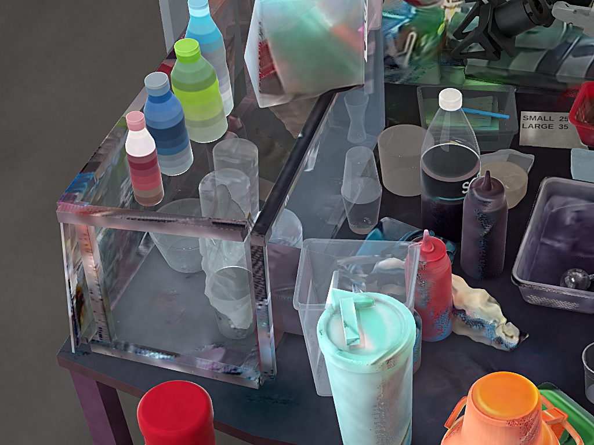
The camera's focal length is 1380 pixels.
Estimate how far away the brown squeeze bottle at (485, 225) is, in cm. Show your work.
Actual size ~ 6.7 cm
Opposite edges: (462, 224), (506, 226)
Apparent size = sqrt((506 - 462)**2 + (226 - 224)**2) = 44 px
Distance = focal length * actual size / apparent size = 1380 * 6.7 / 44 = 210.1 cm
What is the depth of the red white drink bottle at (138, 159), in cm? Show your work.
Actual size ~ 3.8 cm
Opposite edges: (128, 161), (157, 156)
Apparent size = sqrt((157 - 128)**2 + (161 - 156)**2) = 29 px
Distance = focal length * actual size / apparent size = 1380 * 3.8 / 29 = 180.8 cm
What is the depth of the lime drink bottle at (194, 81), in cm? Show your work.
Actual size ~ 15.3 cm
Opposite edges: (180, 40), (214, 140)
Apparent size = sqrt((214 - 180)**2 + (140 - 40)**2) = 106 px
Distance = focal length * actual size / apparent size = 1380 * 15.3 / 106 = 199.2 cm
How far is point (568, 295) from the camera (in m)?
2.030
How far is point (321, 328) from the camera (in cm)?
176.5
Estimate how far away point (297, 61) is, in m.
1.963
